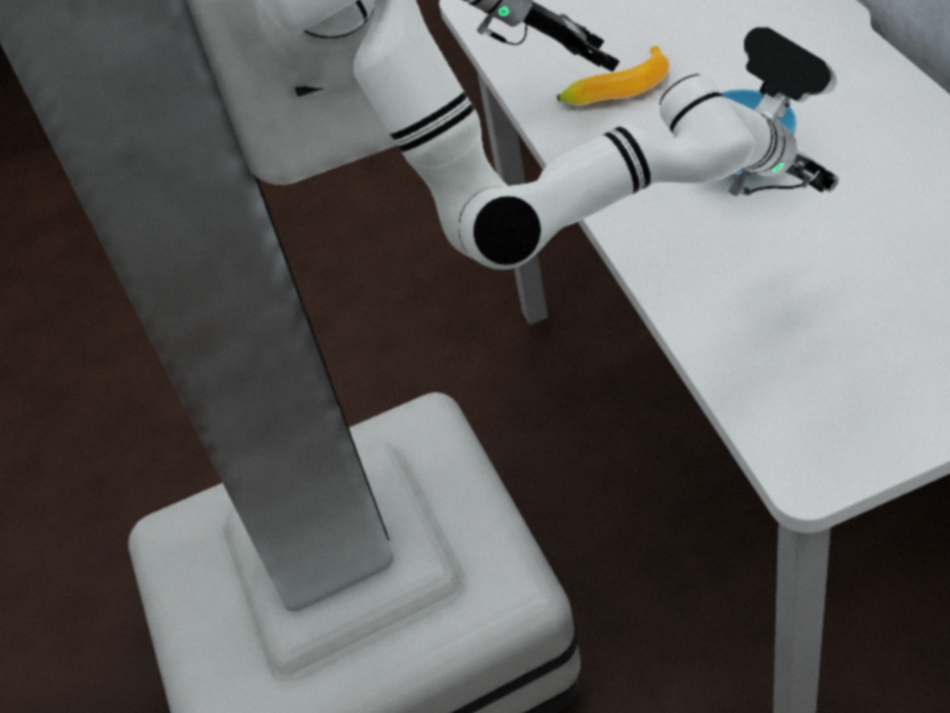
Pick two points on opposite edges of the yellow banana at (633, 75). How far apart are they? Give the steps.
Real span ≈ 16.3 cm
Endpoints: (571, 104), (668, 59)
Span in the image = √((668 − 571)² + (104 − 59)²) = 107 px
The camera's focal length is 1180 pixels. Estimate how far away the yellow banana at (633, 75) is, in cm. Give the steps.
Distance = focal length × real span / span in the image = 1180 × 16.3 / 107 = 179.8 cm
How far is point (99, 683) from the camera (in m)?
1.95
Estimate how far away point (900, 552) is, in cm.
201.9
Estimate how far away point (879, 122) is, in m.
1.67
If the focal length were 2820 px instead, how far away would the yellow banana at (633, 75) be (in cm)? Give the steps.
Distance = focal length × real span / span in the image = 2820 × 16.3 / 107 = 429.6 cm
